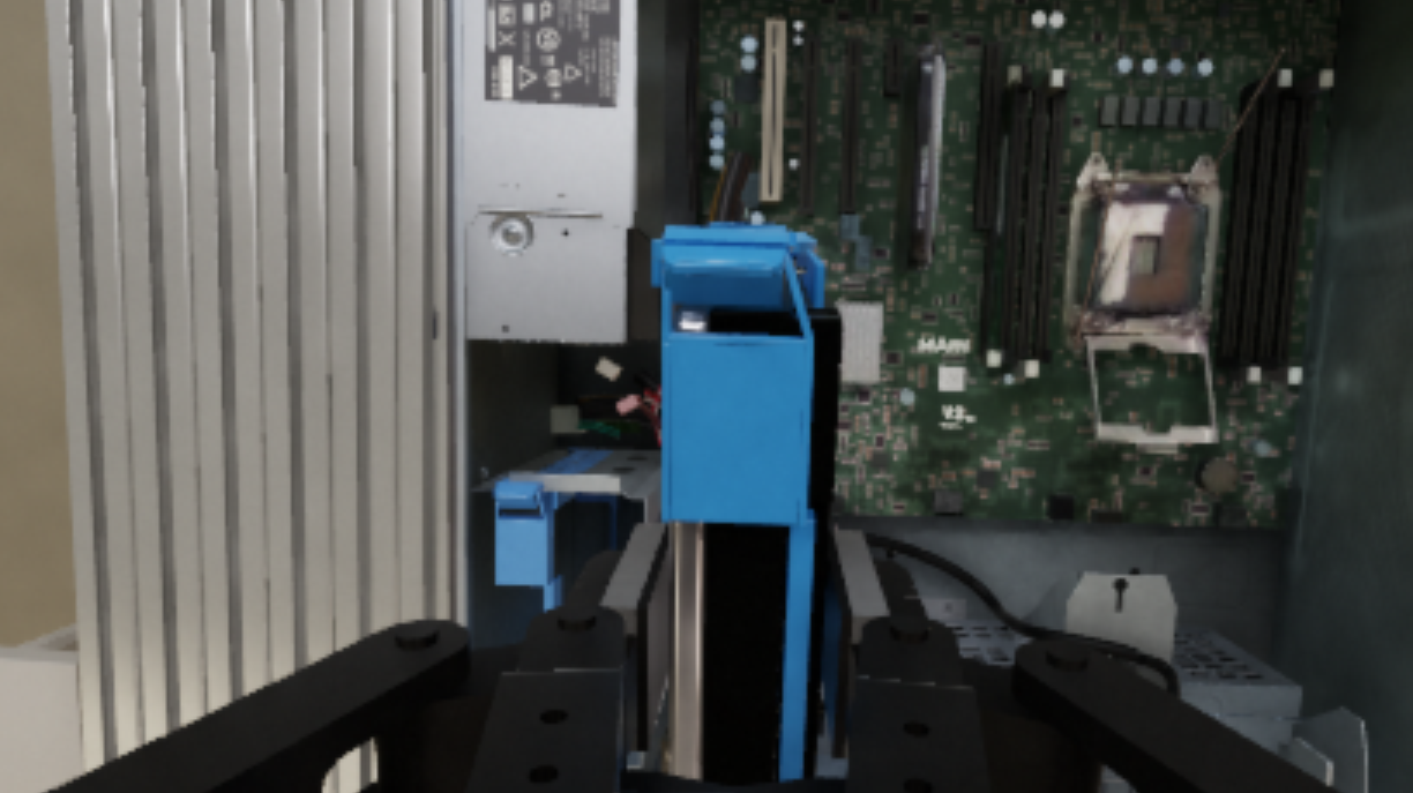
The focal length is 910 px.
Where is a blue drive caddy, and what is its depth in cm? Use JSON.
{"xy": [725, 451], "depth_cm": 12.7}
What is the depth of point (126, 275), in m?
0.52
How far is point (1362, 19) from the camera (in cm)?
45.4
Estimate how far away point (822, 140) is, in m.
0.47
